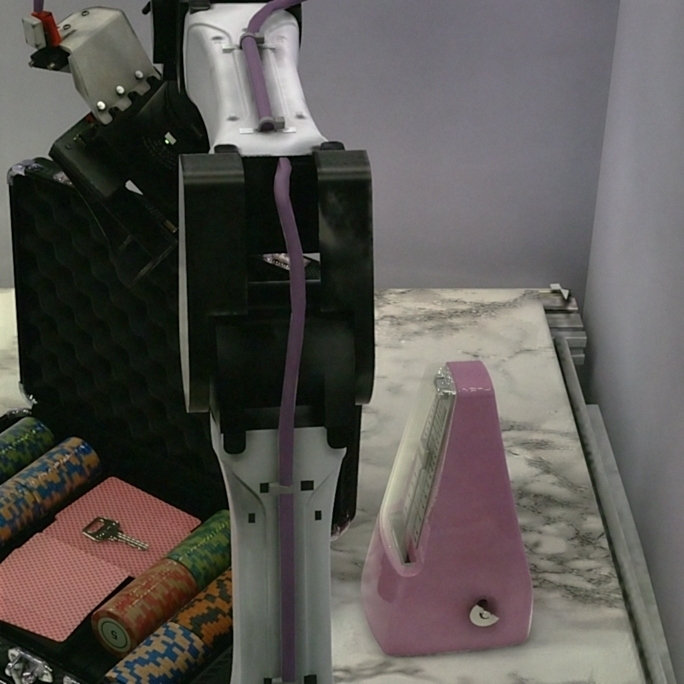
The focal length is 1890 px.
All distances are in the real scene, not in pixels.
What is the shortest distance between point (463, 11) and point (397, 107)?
0.104 meters

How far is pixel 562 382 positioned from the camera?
158.2cm

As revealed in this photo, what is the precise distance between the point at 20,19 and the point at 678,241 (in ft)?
1.930

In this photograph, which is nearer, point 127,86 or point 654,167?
point 127,86

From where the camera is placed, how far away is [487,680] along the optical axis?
1276mm

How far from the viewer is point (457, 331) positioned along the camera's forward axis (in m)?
1.642

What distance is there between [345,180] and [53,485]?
55.3 cm

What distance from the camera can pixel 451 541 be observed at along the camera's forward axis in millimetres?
1256

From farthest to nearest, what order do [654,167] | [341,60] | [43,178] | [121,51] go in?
1. [341,60]
2. [654,167]
3. [43,178]
4. [121,51]

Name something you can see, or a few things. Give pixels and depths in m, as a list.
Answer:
- pink playing cards (83, 578): 1.302 m
- silver key (107, 533): 1.345 m

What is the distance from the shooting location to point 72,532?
4.426ft

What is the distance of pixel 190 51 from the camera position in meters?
1.041

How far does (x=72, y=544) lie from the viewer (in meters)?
1.337

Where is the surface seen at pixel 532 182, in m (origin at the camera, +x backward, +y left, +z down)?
(-1.685, -0.170, -0.142)

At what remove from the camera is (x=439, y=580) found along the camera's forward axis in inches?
49.89

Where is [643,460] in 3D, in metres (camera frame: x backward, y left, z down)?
(-1.467, -0.234, 0.092)

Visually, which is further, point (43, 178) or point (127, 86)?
point (43, 178)

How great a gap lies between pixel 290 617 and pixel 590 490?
0.570 meters
